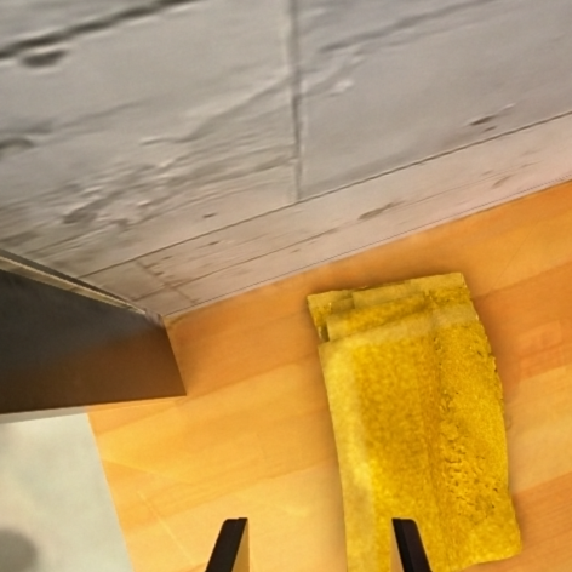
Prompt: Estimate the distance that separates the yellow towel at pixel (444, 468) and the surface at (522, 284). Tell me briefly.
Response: I get 12.4 cm.

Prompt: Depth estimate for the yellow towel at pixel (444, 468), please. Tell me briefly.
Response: 27.3 cm or so.

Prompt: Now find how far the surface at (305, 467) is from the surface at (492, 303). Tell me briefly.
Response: Estimated: 15.3 cm.

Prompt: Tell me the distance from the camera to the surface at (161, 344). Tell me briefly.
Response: 28.5 cm, roughly.

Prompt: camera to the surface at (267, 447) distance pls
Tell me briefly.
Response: 29.2 cm or so.

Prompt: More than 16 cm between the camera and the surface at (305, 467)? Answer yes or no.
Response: yes

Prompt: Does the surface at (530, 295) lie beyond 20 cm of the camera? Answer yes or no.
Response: yes

